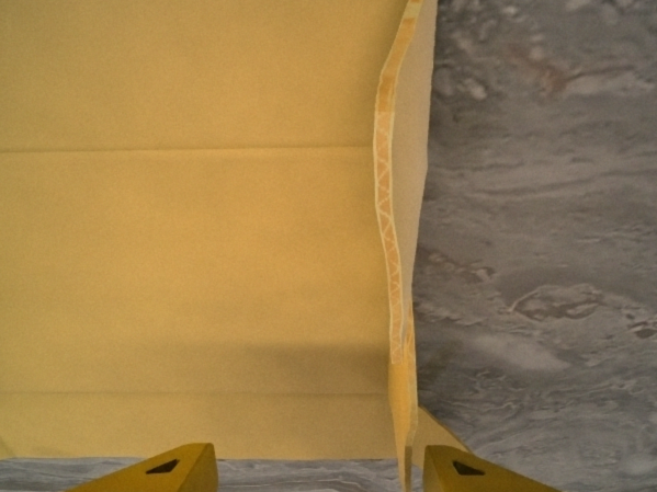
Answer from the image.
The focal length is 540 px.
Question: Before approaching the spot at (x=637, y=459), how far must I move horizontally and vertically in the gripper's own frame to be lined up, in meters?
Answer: right by 0.122 meters, down by 0.081 meters

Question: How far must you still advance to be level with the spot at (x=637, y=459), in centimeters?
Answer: 7.2 centimeters

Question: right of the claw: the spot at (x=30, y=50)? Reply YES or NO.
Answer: NO

